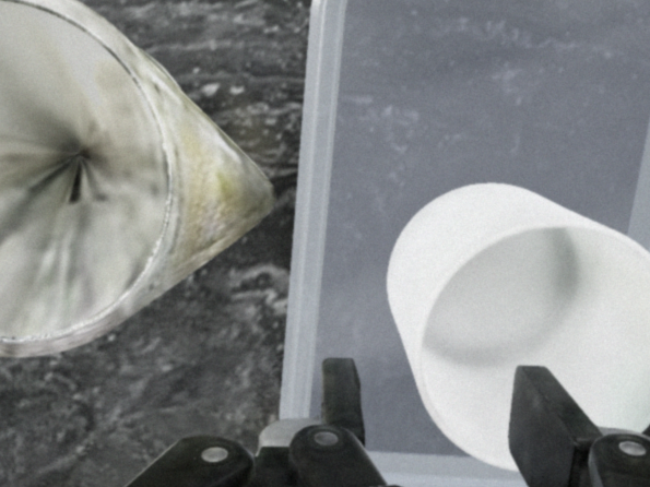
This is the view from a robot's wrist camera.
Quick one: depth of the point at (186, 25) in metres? 0.279 m
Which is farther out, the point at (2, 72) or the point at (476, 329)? the point at (476, 329)
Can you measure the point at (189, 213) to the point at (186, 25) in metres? 0.102 m
